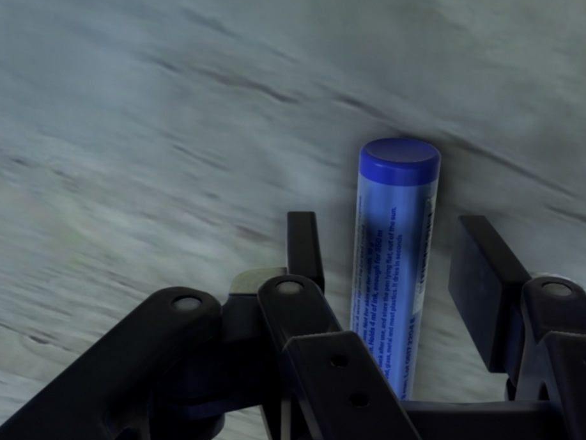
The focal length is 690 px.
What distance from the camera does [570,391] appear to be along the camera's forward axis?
0.092 m

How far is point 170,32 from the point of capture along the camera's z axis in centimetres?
15.7

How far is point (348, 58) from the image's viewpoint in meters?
0.161

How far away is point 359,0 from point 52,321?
11.8cm

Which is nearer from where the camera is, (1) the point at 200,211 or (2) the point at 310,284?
(2) the point at 310,284

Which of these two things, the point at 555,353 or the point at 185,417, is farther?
the point at 185,417

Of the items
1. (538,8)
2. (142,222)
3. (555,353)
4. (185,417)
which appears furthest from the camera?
(142,222)

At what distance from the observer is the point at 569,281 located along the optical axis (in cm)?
13.0

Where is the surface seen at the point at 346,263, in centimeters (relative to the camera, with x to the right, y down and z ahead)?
(1.4, 1.2, 18.5)

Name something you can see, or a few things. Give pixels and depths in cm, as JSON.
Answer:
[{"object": "marker", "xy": [393, 339], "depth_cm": 17.3}]

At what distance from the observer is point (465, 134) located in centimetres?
17.0

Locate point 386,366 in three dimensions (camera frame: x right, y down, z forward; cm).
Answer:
(2.4, 3.8, 17.7)

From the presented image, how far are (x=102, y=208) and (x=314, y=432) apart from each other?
4.16 inches

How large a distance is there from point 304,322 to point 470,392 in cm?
10.9

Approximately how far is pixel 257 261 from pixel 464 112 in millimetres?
65

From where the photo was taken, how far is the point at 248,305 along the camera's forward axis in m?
0.131

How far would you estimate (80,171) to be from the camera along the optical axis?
0.171m

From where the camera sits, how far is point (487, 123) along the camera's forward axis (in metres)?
0.169
